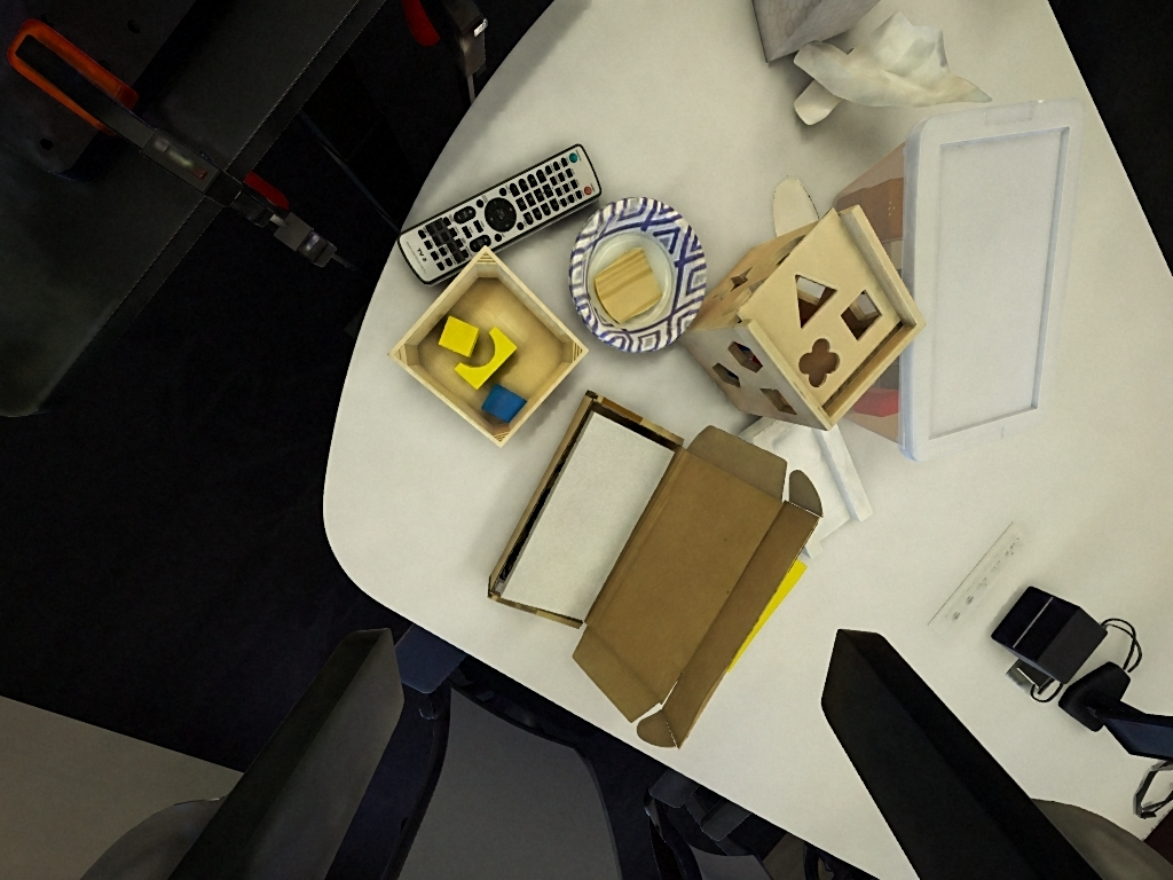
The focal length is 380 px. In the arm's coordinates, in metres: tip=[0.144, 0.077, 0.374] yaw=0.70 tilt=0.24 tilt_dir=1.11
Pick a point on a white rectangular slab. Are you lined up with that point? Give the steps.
White rectangular slab: pixel (571, 511)
Spot straight below the gripper: (520, 409)
Offset right in the picture ≈ 0.048 m
Offset up in the picture ≈ -0.109 m
Picture right, in the arm's axes = (cos(yaw), sin(yaw)) = (cos(0.70), sin(0.70)) = (0.765, 0.644)
Picture up, in the arm's axes = (-sin(yaw), cos(yaw)) = (-0.644, 0.765)
Move = offset right × picture right + offset up × picture up = 0.048 × (0.765, 0.644) + (-0.109) × (-0.644, 0.765) = (0.107, -0.052) m
Goal = tip + move = (0.144, 0.077) + (0.107, -0.052) = (0.251, 0.025) m
Distance to move = √(0.107² + (-0.052)²) = 0.119 m
Lined up (within 0.02 m)? 0.119 ≥ 0.02, so no
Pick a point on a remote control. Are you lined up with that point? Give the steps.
Remote control: pixel (552, 202)
Spot straight below the gripper: (520, 409)
Offset right in the picture ≈ 0.038 m
Offset up in the picture ≈ 0.206 m
Picture right, in the arm's axes = (cos(yaw), sin(yaw)) = (cos(0.70), sin(0.70)) = (0.765, 0.644)
Picture up, in the arm's axes = (-sin(yaw), cos(yaw)) = (-0.644, 0.765)
Move = offset right × picture right + offset up × picture up = 0.038 × (0.765, 0.644) + 0.206 × (-0.644, 0.765) = (-0.104, 0.182) m
Goal = tip + move = (0.144, 0.077) + (-0.104, 0.182) = (0.040, 0.259) m
Distance to move = √((-0.104)² + 0.182²) = 0.210 m
Lined up (within 0.02 m)? 0.210 ≥ 0.02, so no
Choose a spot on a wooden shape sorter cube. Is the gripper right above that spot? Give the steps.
Wooden shape sorter cube: pixel (842, 359)
Spot straight below the gripper: (520, 409)
Offset right in the picture ≈ 0.301 m
Offset up in the picture ≈ 0.054 m
Picture right, in the arm's axes = (cos(yaw), sin(yaw)) = (cos(0.70), sin(0.70)) = (0.765, 0.644)
Picture up, in the arm's axes = (-sin(yaw), cos(yaw)) = (-0.644, 0.765)
Move = offset right × picture right + offset up × picture up = 0.301 × (0.765, 0.644) + 0.054 × (-0.644, 0.765) = (0.195, 0.235) m
Goal = tip + move = (0.144, 0.077) + (0.195, 0.235) = (0.339, 0.312) m
Distance to move = √(0.195² + 0.235²) = 0.305 m
Lined up (within 0.02 m)? 0.305 ≥ 0.02, so no
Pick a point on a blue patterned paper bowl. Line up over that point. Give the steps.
Blue patterned paper bowl: pixel (654, 220)
Spot straight below the gripper: (520, 409)
Offset right in the picture ≈ 0.144 m
Offset up in the picture ≈ 0.195 m
Picture right, in the arm's axes = (cos(yaw), sin(yaw)) = (cos(0.70), sin(0.70)) = (0.765, 0.644)
Picture up, in the arm's axes = (-sin(yaw), cos(yaw)) = (-0.644, 0.765)
Move = offset right × picture right + offset up × picture up = 0.144 × (0.765, 0.644) + 0.195 × (-0.644, 0.765) = (-0.015, 0.242) m
Goal = tip + move = (0.144, 0.077) + (-0.015, 0.242) = (0.129, 0.319) m
Distance to move = √((-0.015)² + 0.242²) = 0.242 m
Lined up before moving (within 0.02 m)? 0.242 ≥ 0.02, so no
